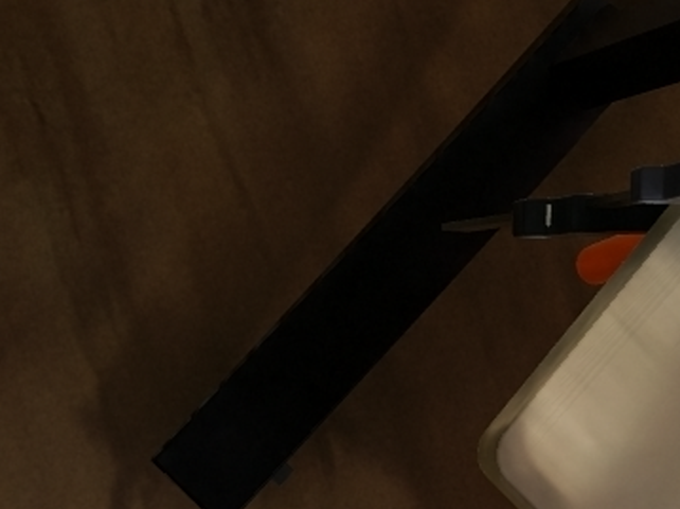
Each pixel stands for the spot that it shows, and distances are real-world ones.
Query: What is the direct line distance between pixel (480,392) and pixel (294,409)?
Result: 0.24 m
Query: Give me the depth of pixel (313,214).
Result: 1.55 m
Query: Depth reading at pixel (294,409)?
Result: 1.41 m
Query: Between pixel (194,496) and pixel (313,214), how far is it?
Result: 0.29 m
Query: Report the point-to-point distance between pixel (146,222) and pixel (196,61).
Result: 0.14 m
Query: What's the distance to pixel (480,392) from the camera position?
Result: 1.60 m
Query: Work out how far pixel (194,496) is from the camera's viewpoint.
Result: 1.38 m
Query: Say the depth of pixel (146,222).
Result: 1.50 m
